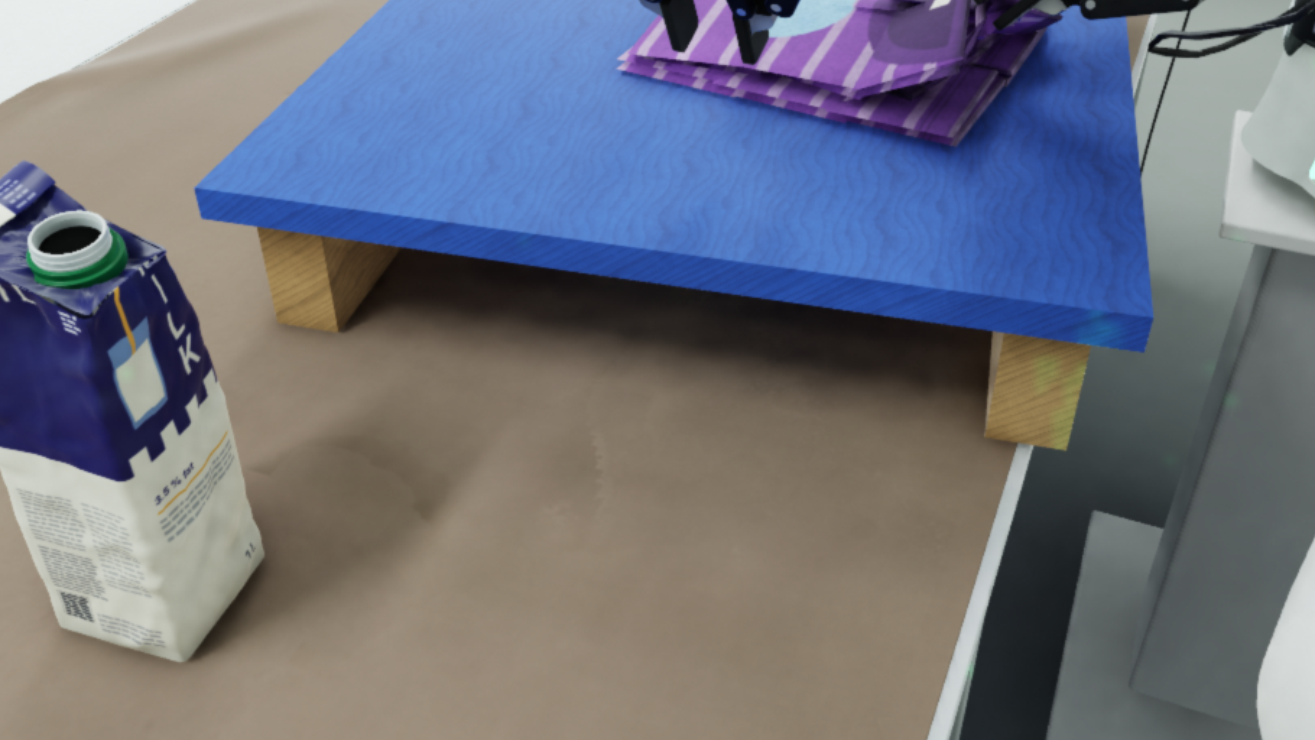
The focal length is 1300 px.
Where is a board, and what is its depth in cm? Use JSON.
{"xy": [454, 158], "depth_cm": 71.6}
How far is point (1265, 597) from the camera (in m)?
1.27
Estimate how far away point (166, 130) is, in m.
0.97
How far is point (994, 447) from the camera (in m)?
0.66
